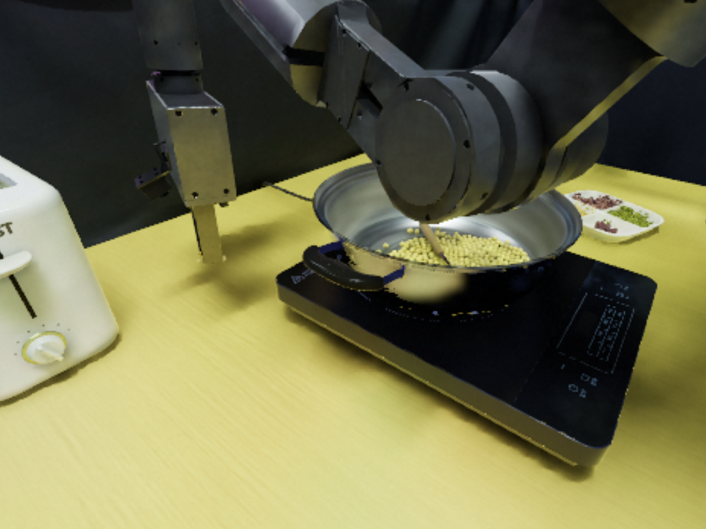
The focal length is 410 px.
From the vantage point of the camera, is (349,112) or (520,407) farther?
(520,407)

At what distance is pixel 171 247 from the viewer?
63.6 cm

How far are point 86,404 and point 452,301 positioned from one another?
0.34m

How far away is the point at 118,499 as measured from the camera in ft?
1.04

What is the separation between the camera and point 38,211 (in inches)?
14.30

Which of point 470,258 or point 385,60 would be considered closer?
point 385,60

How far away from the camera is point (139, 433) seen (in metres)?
0.36

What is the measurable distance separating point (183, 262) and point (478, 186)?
1.625 ft

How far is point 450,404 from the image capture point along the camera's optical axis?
1.229 ft

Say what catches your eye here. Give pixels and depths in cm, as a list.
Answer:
- white divided dish [628, 229]: 64.9 cm
- silver steel pot [353, 212]: 52.1 cm

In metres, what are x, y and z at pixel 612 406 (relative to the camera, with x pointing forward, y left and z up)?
(0.300, -0.206, -0.112)

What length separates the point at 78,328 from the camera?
1.366ft

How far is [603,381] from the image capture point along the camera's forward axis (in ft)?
1.05

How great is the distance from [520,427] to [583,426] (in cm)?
4.5

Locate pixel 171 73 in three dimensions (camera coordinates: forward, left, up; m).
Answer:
(0.390, 0.158, 0.171)

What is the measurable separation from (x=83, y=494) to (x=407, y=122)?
1.145ft

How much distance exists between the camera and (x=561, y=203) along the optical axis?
0.44 meters

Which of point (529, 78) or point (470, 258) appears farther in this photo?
point (470, 258)
